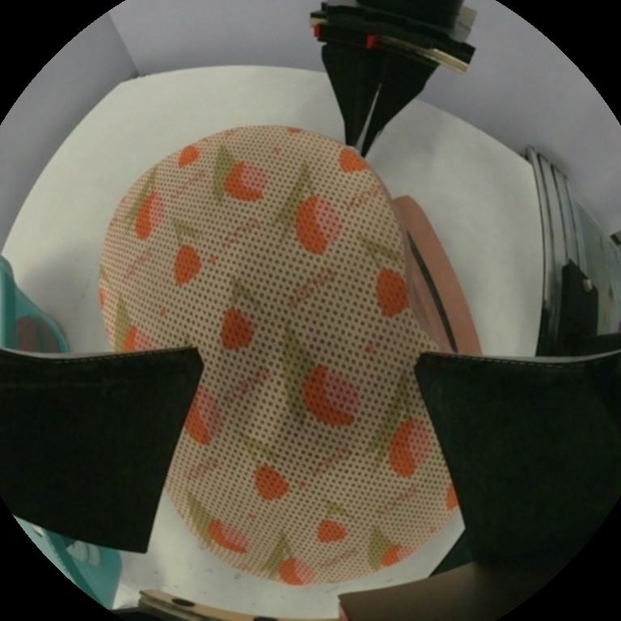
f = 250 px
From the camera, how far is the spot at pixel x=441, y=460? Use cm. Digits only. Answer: 10.2
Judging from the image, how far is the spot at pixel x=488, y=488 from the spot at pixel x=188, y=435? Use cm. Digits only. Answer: 12.9
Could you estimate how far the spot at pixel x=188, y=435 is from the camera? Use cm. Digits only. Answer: 10.7
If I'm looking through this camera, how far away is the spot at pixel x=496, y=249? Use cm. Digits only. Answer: 16.2
